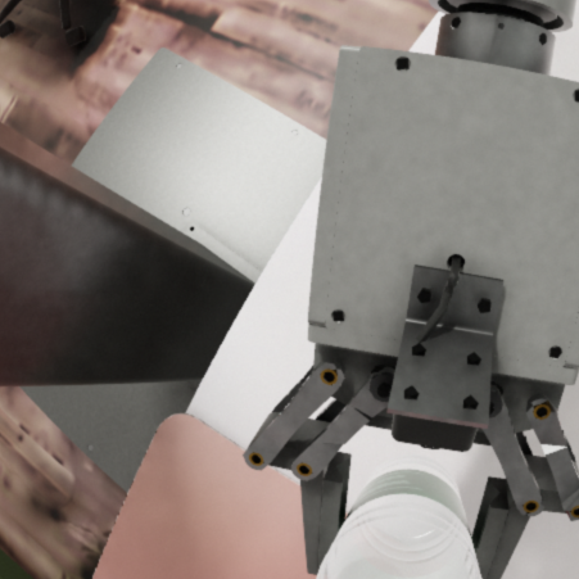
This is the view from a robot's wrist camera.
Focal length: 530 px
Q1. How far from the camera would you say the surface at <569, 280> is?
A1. 14.2 cm

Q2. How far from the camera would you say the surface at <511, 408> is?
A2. 16.6 cm

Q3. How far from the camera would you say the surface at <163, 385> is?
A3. 71.7 cm

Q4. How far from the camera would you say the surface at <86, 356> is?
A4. 38.9 cm

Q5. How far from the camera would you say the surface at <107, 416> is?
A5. 73.3 cm

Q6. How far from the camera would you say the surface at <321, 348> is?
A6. 18.1 cm

